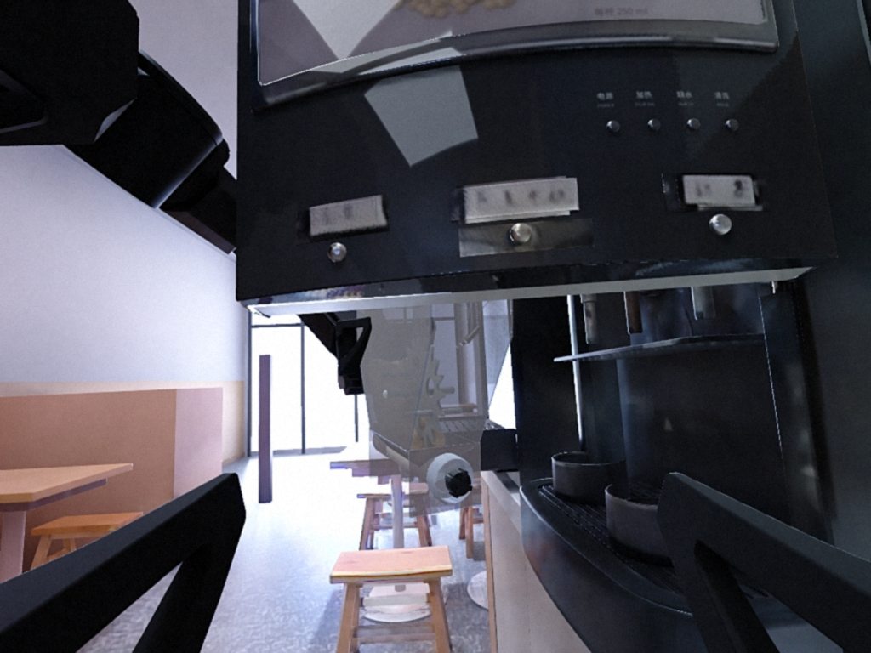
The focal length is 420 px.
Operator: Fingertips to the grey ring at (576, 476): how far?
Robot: 0.350 m
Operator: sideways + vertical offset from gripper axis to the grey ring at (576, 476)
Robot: right by 0.130 m; down by 0.211 m
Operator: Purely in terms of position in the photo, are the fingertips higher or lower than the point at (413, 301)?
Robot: lower
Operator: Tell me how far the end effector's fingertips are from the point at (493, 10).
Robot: 0.197 m
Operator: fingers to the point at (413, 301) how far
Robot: 0.144 m
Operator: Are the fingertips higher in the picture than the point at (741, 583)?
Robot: yes
